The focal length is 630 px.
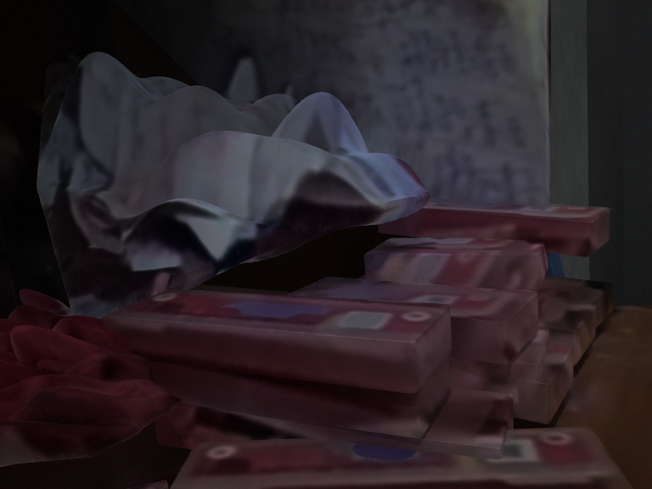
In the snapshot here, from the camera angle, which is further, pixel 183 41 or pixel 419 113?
pixel 183 41

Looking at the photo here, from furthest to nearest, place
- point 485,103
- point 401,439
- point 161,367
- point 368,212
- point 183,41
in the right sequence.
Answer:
point 183,41 > point 485,103 > point 368,212 > point 161,367 > point 401,439

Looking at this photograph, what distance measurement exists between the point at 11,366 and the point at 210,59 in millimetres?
160

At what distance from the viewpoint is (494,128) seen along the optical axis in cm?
20.8

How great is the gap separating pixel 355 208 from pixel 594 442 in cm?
8.2

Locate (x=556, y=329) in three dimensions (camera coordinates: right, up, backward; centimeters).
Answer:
(6.3, -2.3, -17.4)

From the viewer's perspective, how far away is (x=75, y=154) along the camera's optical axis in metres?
0.21

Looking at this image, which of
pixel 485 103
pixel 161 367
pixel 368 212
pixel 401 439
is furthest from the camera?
pixel 485 103

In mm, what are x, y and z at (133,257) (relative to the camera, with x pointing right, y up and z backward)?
(-55, -4, -181)

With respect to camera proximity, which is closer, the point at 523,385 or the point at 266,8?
the point at 523,385

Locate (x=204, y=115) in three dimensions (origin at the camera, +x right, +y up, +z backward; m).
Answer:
(-0.036, 0.038, -0.185)

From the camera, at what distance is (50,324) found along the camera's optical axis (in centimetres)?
17.3

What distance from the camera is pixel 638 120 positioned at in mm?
1763

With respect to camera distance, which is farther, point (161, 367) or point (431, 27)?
point (431, 27)

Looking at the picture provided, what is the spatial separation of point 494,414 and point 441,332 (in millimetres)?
21

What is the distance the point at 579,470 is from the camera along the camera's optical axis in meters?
0.12

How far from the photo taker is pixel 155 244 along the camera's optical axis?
17.4 cm

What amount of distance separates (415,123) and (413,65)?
19 mm

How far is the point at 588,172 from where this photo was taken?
1.40 m

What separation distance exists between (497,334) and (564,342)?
1.70 inches

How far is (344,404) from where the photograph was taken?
13.0 centimetres

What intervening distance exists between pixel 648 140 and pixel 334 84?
5.866 ft

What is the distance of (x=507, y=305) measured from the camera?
0.15 meters
